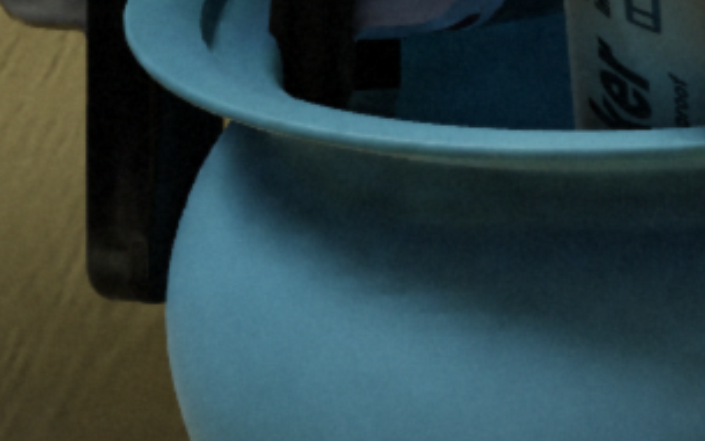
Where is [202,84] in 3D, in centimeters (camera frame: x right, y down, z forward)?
(-1.3, -1.2, 30.5)

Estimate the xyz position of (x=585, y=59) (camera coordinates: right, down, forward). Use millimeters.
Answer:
(20, -14, 295)

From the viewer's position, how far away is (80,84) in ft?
2.09

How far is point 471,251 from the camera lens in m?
0.30

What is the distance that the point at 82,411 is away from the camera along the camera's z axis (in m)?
0.50

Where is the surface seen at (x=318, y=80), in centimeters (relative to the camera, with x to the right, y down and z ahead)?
(-0.3, -1.4, 33.2)

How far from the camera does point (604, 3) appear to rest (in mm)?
283

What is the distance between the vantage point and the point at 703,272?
11.52 inches

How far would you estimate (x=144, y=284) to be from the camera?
339 mm

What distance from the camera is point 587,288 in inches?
11.55

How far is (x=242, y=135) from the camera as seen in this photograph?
330 mm

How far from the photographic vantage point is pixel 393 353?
0.983 feet
